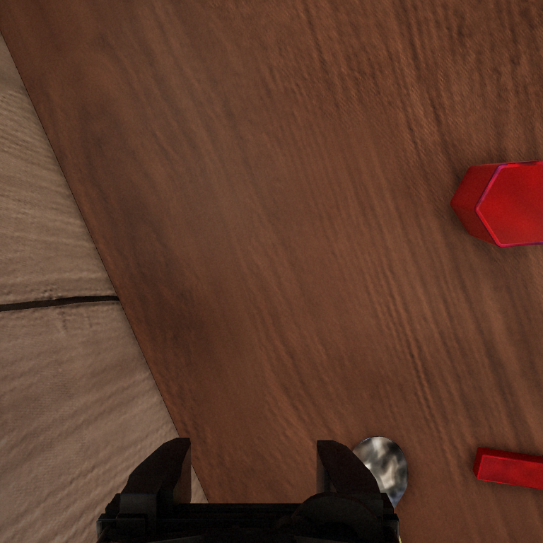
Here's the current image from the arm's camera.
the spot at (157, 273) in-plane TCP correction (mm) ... 59 left and 81 up
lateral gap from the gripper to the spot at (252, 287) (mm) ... 3 left
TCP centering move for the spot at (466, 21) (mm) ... 102 right and 205 up
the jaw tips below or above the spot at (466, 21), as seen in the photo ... below
